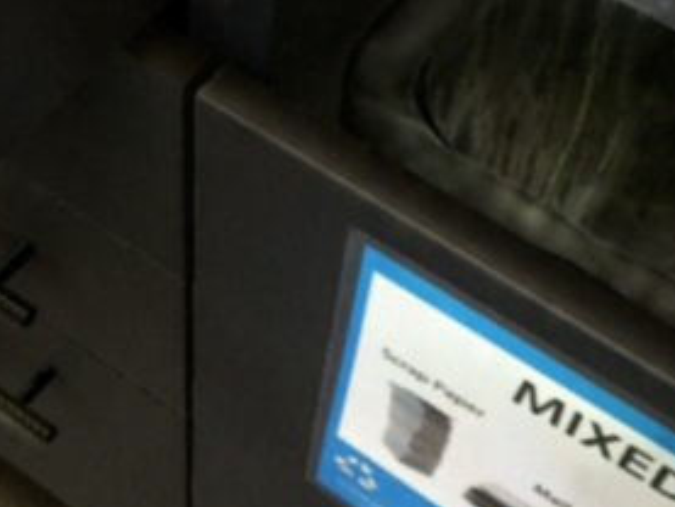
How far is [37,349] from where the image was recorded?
2.509 ft

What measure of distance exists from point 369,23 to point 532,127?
0.623 feet

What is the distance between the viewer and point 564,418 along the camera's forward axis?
0.462 metres

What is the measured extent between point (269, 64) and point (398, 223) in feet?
0.248

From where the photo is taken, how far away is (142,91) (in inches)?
19.01

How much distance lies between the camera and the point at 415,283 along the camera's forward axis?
45.7 centimetres

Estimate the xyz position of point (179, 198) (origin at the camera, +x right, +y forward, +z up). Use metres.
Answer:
(-0.065, 0.526, 0.023)

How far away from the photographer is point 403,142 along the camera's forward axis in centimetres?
47.7

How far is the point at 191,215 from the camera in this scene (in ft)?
1.775

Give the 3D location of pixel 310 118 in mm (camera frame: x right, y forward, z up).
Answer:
(-10, 455, 48)

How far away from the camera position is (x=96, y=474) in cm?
87.5

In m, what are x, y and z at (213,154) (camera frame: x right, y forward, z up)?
(-0.047, 0.477, 0.037)

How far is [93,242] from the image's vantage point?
1.989 feet

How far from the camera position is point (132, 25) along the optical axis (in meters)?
0.446
